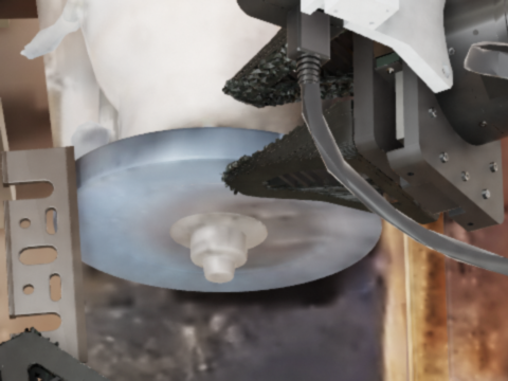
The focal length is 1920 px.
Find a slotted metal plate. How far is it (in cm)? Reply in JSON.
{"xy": [36, 235], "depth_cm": 76.1}
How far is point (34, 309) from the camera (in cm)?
74.8
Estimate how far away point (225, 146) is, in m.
0.755
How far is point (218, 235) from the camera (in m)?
0.803
